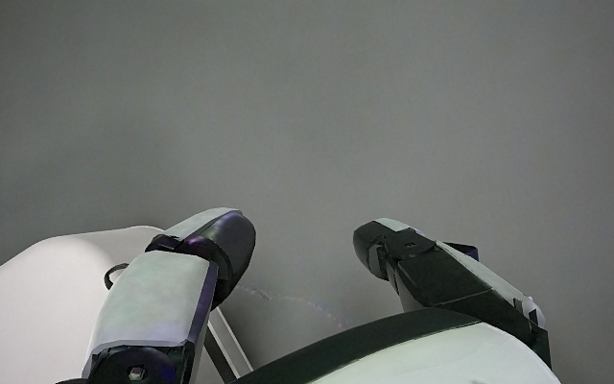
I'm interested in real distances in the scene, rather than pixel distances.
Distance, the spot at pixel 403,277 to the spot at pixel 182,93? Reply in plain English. Somewhere around 9.9 inches.
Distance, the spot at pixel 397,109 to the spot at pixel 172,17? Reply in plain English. Somewhere around 7.1 inches.
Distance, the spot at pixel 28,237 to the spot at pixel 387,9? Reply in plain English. Somewhere around 11.9 inches.
